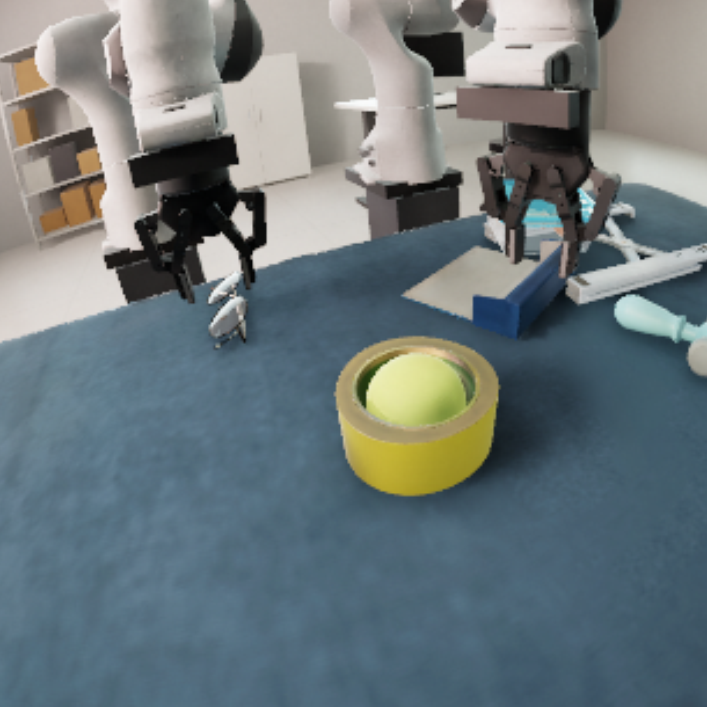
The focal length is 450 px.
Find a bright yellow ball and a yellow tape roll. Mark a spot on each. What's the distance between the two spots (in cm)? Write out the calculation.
Bright yellow ball: at (409, 397), depth ≈ 25.2 cm
Yellow tape roll: at (388, 455), depth ≈ 23.7 cm
Offset in the image plane ≈ 3.3 cm
Depth offset = 25.2 - 23.7 = 1.5 cm
Total distance = sqrt(offset in the image plane^2 + depth offset^2) = sqrt(3.3^2 + 1.5^2) = 3.6 cm
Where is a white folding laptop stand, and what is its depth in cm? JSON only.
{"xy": [594, 281], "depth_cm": 42.1}
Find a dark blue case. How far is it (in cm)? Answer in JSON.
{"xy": [490, 288], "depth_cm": 46.2}
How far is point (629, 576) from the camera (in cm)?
17.6
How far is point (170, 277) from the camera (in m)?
0.681
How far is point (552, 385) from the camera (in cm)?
32.3
